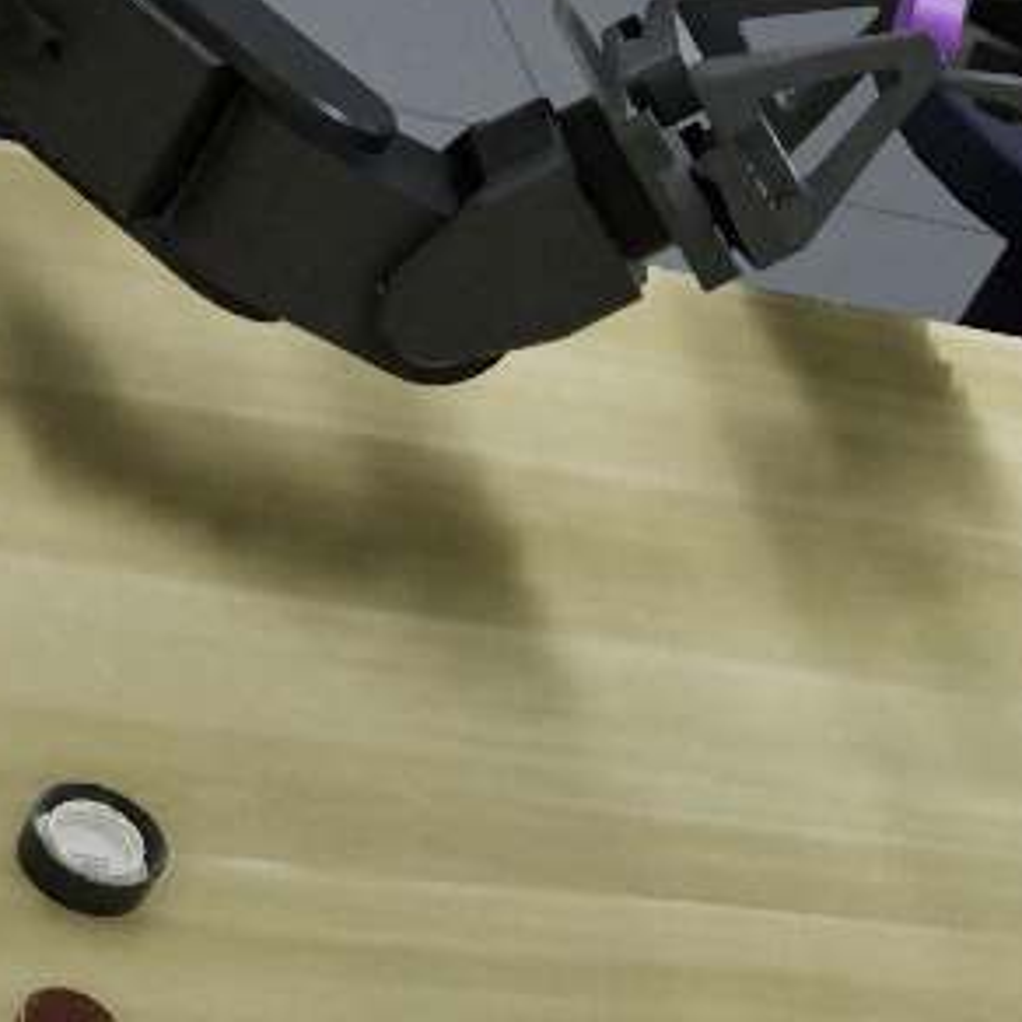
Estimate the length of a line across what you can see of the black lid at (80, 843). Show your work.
Physical size ≈ 4.2 cm
Edge pixels: (28, 818), (155, 881)
Size in pixels = sqrt((155 - 28)^2 + (881 - 818)^2) = 142 px
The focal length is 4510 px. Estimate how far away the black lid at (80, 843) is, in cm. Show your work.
Distance = focal length * physical size / size in pixels = 4510 * 4.2 / 142 = 133.4 cm
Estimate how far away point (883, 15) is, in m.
1.49
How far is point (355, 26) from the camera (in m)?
3.38
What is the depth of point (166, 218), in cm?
146.0
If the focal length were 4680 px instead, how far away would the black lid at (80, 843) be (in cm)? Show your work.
Distance = focal length * physical size / size in pixels = 4680 * 4.2 / 142 = 138.4 cm
